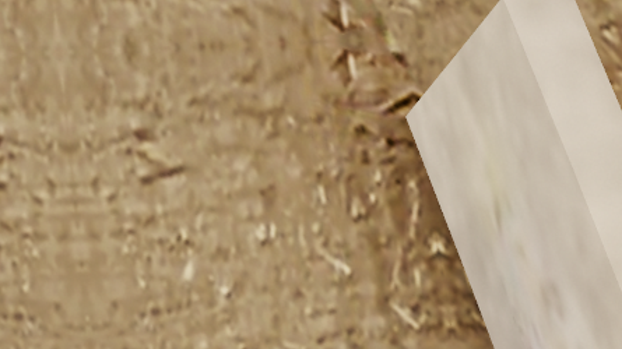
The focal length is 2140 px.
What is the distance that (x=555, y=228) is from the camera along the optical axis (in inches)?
33.42

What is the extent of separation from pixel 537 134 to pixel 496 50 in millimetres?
43

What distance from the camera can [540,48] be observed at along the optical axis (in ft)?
2.734

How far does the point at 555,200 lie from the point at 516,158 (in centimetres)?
3.8

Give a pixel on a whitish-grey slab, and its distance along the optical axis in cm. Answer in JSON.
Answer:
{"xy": [505, 190], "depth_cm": 89.7}

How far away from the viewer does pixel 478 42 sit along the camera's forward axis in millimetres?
882

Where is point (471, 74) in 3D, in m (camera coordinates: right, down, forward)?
(0.068, -0.042, 0.901)

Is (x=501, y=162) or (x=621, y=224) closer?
(x=621, y=224)

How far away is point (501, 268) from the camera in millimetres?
928

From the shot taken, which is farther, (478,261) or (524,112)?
(478,261)

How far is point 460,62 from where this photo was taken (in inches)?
35.84

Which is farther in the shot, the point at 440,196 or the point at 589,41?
the point at 440,196

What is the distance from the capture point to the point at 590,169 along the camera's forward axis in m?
0.814

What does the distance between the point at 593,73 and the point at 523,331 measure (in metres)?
0.140

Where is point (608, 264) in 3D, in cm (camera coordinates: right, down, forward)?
(11.2, 3.4, 80.2)

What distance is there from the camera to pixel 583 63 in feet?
2.732

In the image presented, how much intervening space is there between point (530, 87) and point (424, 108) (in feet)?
0.473

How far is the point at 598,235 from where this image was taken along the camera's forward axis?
0.804m
